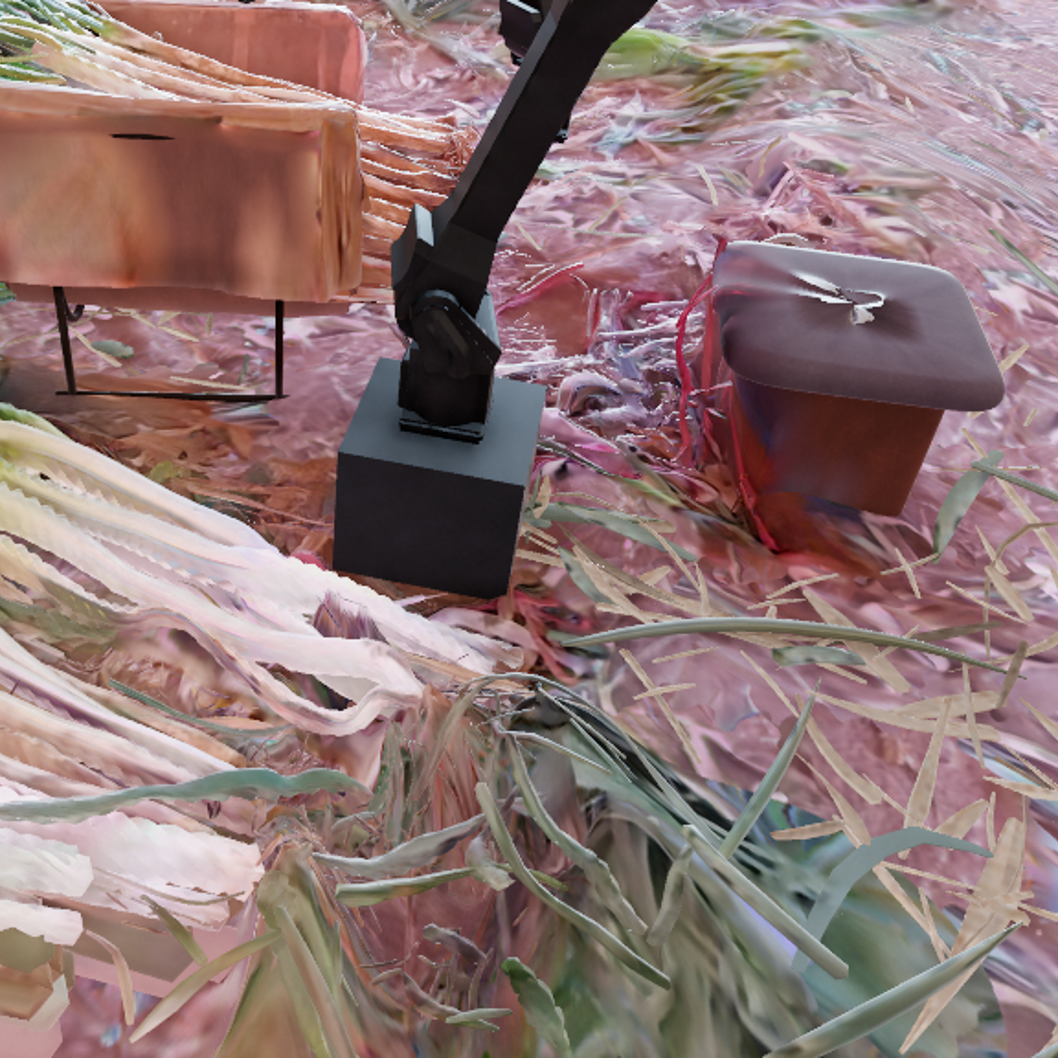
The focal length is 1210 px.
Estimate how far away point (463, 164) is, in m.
1.08
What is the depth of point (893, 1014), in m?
0.66
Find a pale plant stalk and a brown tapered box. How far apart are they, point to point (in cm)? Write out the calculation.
Pale plant stalk: at (96, 748), depth ≈ 75.5 cm
Brown tapered box: at (832, 359), depth ≈ 96.5 cm
Gap in the image plane ≈ 59.9 cm
Depth gap = 96.5 - 75.5 = 21.0 cm
Distance = √(gap in the image plane² + depth gap²) = √(59.9² + 21.0²) = 63.5 cm
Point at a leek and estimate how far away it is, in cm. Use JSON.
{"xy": [140, 586], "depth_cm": 87.6}
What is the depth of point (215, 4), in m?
1.15
